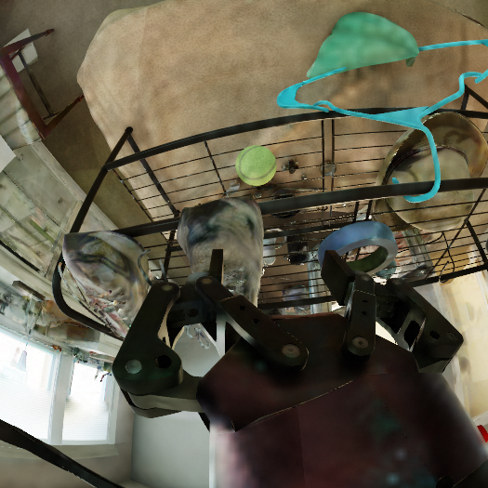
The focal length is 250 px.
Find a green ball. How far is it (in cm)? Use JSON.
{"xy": [253, 160], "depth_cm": 34.6}
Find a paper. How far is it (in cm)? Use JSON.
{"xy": [2, 153], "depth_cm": 80.8}
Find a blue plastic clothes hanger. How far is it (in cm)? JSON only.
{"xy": [288, 99], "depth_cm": 37.2}
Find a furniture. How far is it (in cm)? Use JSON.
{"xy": [7, 100], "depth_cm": 59.9}
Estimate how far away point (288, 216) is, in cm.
68.7
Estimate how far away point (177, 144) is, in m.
0.371
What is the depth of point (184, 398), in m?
0.066
